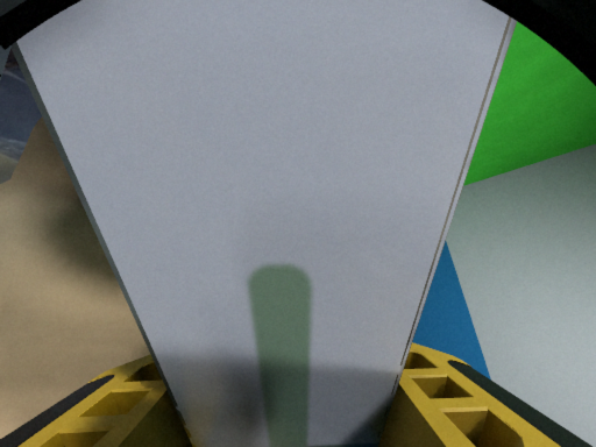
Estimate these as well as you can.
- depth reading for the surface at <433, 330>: 149.0 centimeters.
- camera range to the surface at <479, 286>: 140.8 centimeters.
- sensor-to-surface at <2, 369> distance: 13.4 centimeters.
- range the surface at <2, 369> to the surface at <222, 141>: 26.4 centimeters.
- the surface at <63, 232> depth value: 17.3 centimeters.
